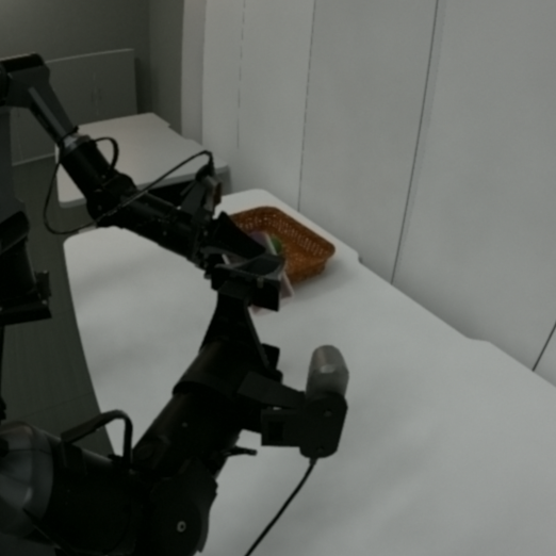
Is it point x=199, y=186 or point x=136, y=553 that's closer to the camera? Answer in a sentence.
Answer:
That would be point x=136, y=553.
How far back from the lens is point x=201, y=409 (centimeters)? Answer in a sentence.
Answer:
It's roughly 25.7 cm from the lens.
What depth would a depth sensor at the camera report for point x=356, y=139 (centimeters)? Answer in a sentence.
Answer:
Its depth is about 88.1 cm.
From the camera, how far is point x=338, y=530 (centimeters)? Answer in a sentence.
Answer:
I'd say 43.6 cm.
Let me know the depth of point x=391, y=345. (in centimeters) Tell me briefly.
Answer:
71.2 cm from the camera.
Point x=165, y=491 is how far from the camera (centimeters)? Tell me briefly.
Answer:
About 19.5 cm from the camera.
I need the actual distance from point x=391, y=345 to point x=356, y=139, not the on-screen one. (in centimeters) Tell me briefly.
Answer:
Around 47.8 cm, point to point.
